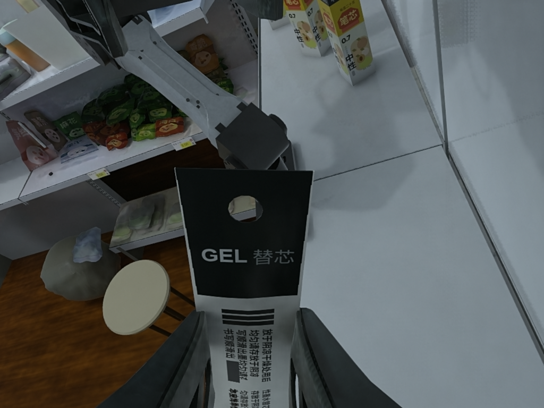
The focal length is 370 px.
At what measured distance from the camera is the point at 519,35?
20.7 cm

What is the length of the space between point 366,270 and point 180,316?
1285 millimetres

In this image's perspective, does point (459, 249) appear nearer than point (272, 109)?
Yes

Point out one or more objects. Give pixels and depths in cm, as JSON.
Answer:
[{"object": "flat snack packet", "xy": [79, 150], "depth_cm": 165.6}, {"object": "green snack bag", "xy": [116, 116], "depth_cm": 152.8}, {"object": "yellow white box", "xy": [348, 46], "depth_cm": 58.4}, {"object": "stool", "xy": [131, 315], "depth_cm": 137.2}]

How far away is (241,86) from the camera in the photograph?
143.4 cm

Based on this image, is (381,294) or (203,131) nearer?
(381,294)

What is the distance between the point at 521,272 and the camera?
0.335 metres

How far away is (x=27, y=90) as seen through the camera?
1.254 metres

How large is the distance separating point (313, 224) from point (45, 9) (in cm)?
105.8

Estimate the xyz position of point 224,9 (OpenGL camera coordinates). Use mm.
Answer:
(-176, 720, -1350)

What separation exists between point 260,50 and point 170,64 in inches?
16.47

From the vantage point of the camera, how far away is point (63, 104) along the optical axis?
166.4cm

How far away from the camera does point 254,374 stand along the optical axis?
0.107 metres

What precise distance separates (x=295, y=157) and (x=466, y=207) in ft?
0.884

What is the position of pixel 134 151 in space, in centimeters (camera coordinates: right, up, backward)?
(-55.6, 21.2, -147.7)

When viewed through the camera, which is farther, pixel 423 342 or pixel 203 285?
pixel 423 342

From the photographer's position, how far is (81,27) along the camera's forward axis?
0.580ft

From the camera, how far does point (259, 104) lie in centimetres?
72.5
